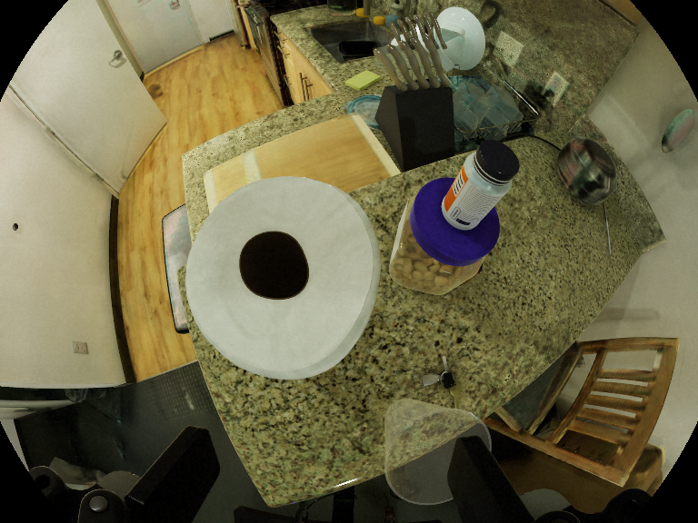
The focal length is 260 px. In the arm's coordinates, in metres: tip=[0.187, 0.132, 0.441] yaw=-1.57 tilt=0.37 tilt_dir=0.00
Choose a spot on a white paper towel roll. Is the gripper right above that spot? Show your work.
White paper towel roll: pixel (309, 271)
Where the gripper would land: (345, 368)
Offset right in the image ≈ -0.018 m
Offset up in the image ≈ 0.079 m
Image right, in the arm's axes = (cos(yaw), sin(yaw)) = (cos(-1.57), sin(-1.57)) = (0.001, -1.000)
Image up, in the arm's axes = (-sin(yaw), cos(yaw)) = (1.000, 0.001)
Move = offset right × image right + offset up × image up = -0.018 × (0.001, -1.000) + 0.079 × (1.000, 0.001) = (0.079, 0.018) m
Target = tip + move = (0.187, 0.132) + (0.079, 0.018) = (0.266, 0.150) m
Length of the move = √(0.079² + 0.018²) = 0.081 m
Lined up (within 0.02 m)? 0.081 ≥ 0.02, so no
